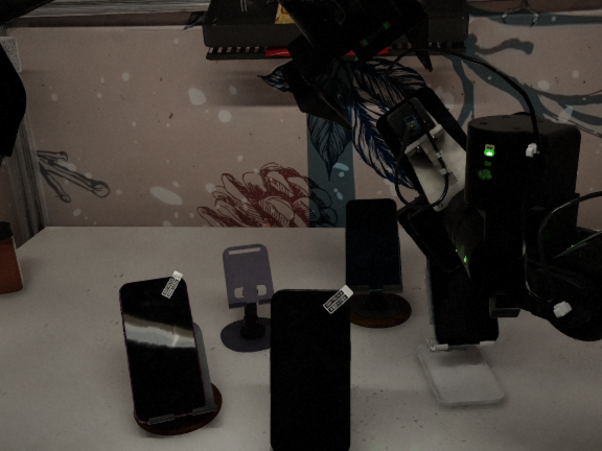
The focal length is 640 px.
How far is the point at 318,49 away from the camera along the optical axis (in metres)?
0.587

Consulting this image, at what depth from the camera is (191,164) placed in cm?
121.8

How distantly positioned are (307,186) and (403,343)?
472 mm

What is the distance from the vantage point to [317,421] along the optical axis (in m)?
0.569

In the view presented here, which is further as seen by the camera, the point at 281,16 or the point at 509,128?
the point at 281,16

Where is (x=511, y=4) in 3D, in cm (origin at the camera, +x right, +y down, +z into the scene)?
(34.5, -36.2, 105.8)

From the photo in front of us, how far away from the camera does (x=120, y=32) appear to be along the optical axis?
3.745 ft

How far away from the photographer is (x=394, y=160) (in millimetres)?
1176

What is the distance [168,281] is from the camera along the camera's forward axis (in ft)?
2.276

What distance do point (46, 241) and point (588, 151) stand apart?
97.7 cm

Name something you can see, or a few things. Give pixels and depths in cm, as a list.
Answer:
- black phone (318, 355): 57.0 cm
- white phone stand (445, 368): 74.0 cm
- purple-grey phone stand (238, 268): 81.5 cm
- round phone stand (391, 310): 86.6 cm

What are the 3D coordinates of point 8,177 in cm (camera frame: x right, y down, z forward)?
(-55.4, -9.0, 121.5)

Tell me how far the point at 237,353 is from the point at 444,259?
1.082ft

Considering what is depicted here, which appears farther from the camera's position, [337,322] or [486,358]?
[486,358]

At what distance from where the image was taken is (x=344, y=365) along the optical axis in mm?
568

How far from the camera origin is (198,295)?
3.102 ft

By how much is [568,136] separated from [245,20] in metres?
0.738

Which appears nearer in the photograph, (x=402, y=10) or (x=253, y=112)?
(x=402, y=10)
